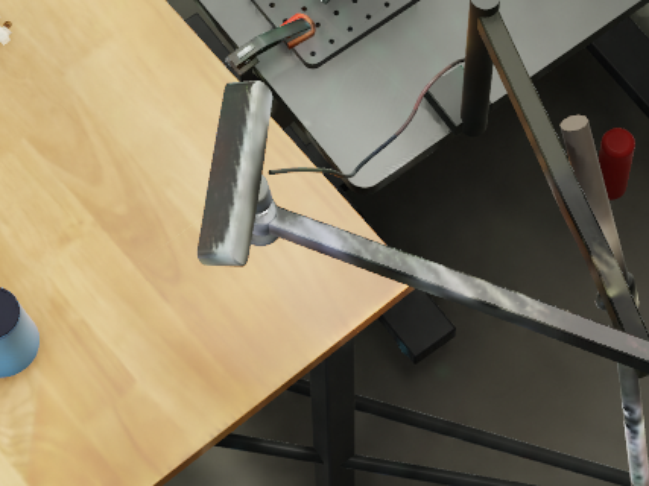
**Question:** Looking at this photo, what's the depth of the point at (339, 299)?
**Answer:** about 8.3 feet

**Question:** For this image, determine the depth of the point at (353, 157).
**Answer:** about 8.7 feet

**Question:** How far is the point at (488, 26) from where the picture was taken?
**Answer:** about 7.9 feet

**Question:** closest to cam between the point at (236, 447) and the point at (34, 274)?
**Answer:** the point at (34, 274)

**Question:** How far into the scene is the point at (470, 117), counting from the camera?
**Answer:** about 8.5 feet

